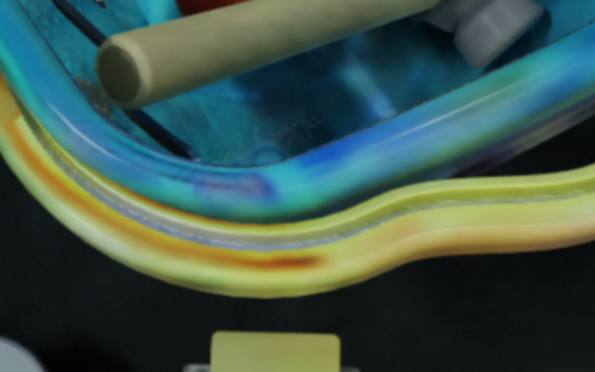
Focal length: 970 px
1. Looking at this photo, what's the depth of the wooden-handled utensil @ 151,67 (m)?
0.187 meters
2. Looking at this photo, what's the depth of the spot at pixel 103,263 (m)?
0.286 meters
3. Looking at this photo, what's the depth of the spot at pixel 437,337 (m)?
0.282 meters
